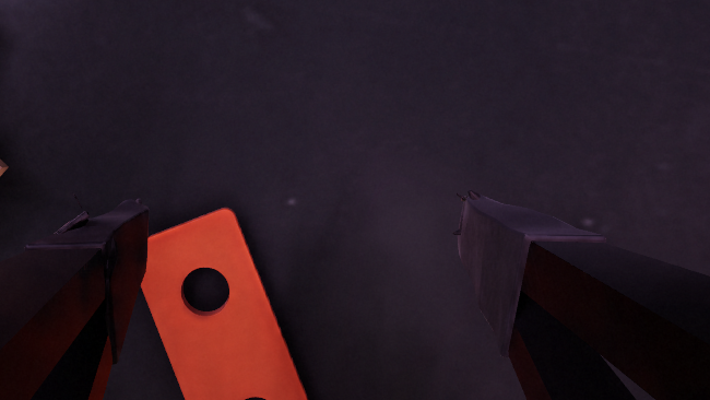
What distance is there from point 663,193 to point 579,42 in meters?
0.046

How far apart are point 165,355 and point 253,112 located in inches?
2.74

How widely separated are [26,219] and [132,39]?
56 millimetres

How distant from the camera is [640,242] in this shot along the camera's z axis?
0.212 metres

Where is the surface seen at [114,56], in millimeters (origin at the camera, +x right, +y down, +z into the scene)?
(-65, -38, 190)

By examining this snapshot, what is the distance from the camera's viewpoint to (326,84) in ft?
0.651

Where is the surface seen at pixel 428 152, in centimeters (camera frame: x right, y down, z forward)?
(1.9, -1.3, 20.3)

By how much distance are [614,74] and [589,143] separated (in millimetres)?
19

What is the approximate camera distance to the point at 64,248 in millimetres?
110

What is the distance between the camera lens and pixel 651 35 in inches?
8.20

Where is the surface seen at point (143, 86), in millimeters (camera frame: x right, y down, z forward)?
(-57, -30, 192)

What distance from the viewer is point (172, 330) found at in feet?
0.632

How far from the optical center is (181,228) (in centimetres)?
19.1

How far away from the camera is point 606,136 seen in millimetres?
209

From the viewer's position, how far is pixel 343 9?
0.197 metres

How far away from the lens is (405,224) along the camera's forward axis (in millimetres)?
204
